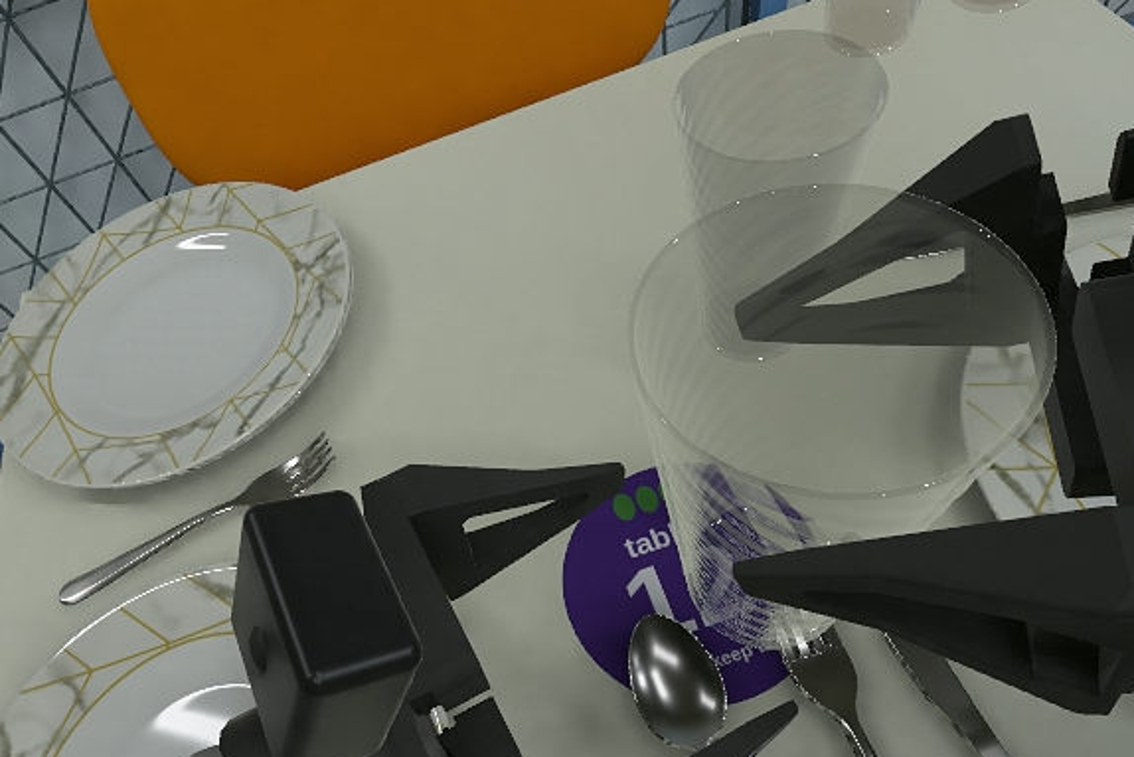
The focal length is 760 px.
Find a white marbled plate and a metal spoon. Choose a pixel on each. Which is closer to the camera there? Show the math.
White marbled plate: at (135, 299), depth ≈ 54.1 cm
Metal spoon: at (670, 698), depth ≈ 33.6 cm
Compare the depths: 33.6 < 54.1
Closer to the camera: metal spoon
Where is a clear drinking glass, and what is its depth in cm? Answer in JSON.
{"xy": [793, 416], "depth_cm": 24.8}
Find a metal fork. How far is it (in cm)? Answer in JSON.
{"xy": [838, 692], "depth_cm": 32.2}
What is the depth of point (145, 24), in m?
0.825
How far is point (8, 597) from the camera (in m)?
0.449
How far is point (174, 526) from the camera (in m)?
0.450
